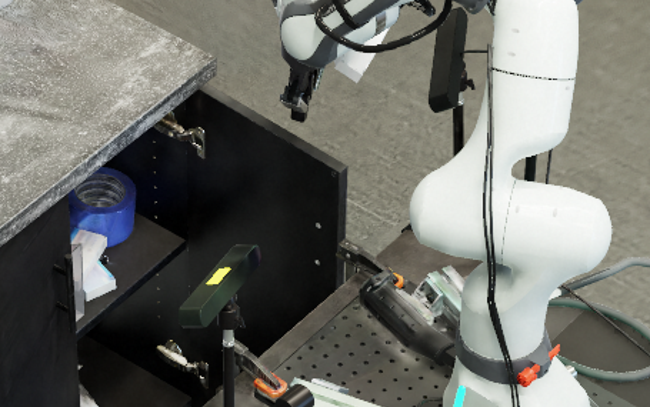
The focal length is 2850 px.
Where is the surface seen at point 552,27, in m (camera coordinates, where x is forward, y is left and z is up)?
(3.516, -0.281, 0.217)

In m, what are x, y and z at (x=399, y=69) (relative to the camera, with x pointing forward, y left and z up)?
(5.601, -0.146, 0.264)

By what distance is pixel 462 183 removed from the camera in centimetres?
356.3

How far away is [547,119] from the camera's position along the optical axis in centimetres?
353.5

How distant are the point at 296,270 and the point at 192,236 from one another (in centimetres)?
22.9

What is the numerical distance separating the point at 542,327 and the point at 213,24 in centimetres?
210.9

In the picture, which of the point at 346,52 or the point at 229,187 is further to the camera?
the point at 229,187

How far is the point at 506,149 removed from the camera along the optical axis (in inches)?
139.34

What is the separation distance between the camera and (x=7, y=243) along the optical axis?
4.06m

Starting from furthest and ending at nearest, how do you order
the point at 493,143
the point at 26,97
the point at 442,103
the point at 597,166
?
the point at 597,166 → the point at 26,97 → the point at 442,103 → the point at 493,143

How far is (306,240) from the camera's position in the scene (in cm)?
430.5

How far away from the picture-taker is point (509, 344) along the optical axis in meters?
3.68

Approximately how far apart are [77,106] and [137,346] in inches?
28.43

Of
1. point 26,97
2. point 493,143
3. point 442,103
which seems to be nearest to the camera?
point 493,143

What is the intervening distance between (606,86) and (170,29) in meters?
0.87

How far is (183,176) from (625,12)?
5.184 feet

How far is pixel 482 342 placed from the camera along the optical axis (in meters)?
3.69

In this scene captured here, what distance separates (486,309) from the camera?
364.9 cm

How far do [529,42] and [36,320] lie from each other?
1042 millimetres

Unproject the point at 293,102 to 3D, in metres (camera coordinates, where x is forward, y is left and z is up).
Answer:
(4.098, 0.045, 0.146)

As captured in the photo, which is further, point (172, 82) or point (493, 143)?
point (172, 82)

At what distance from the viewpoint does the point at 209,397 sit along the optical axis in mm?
4734
